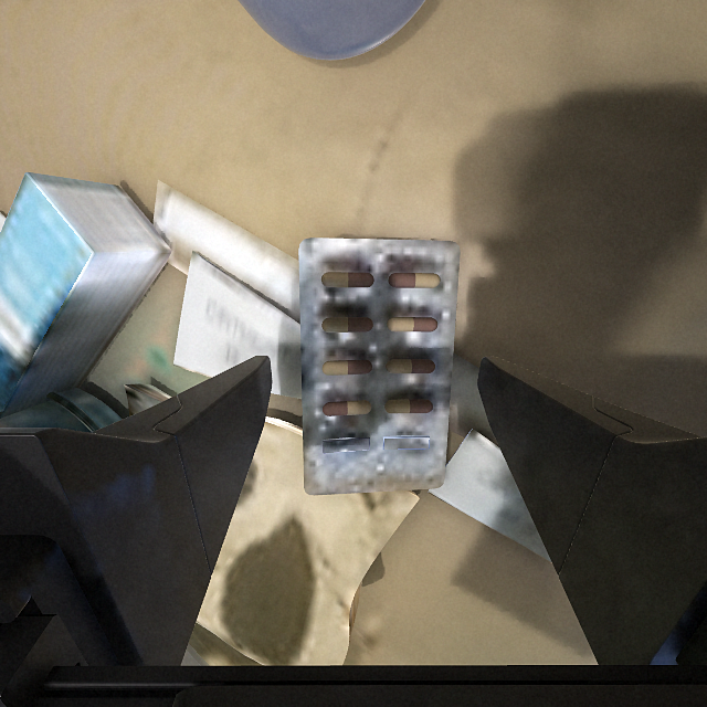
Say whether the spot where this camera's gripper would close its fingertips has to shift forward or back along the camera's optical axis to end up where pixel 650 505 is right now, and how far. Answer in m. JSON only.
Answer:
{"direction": "back", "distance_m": 0.058}

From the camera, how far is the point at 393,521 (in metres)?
0.156

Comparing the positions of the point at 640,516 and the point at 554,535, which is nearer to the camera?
the point at 640,516

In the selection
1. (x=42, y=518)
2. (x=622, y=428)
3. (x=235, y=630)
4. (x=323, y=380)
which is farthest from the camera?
(x=235, y=630)

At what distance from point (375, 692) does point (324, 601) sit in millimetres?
151

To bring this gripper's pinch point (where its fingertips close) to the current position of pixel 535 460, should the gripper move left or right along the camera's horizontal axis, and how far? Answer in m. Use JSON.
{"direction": "right", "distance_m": 0.035}

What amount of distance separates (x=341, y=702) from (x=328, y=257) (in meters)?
0.120

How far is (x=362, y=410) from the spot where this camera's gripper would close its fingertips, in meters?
0.032

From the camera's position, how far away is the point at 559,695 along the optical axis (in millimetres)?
28

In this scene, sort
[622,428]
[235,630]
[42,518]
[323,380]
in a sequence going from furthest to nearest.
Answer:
[235,630] → [323,380] → [622,428] → [42,518]

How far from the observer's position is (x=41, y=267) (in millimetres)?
152

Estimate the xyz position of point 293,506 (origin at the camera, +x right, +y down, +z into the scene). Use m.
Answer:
(-0.028, 0.072, 0.170)

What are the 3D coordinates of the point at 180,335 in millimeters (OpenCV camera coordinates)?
(-86, -9, 181)

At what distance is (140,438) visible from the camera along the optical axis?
6.0 centimetres

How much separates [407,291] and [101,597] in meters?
0.118

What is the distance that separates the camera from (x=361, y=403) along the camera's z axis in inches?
5.55

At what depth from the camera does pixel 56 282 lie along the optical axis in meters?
0.151

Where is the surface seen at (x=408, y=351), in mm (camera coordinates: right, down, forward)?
(21, -1, 142)

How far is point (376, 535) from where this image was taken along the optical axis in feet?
0.513

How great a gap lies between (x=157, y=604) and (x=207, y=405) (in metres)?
0.033

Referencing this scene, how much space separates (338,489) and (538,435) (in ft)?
0.301

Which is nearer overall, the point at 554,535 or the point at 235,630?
the point at 554,535

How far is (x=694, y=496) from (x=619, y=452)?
0.012m

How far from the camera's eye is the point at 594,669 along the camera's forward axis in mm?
41

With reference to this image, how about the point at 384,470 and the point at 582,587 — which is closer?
the point at 582,587

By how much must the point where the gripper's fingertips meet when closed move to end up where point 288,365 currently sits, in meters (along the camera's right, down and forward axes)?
(-0.035, -0.001, 0.046)

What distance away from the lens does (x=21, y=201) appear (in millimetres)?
146
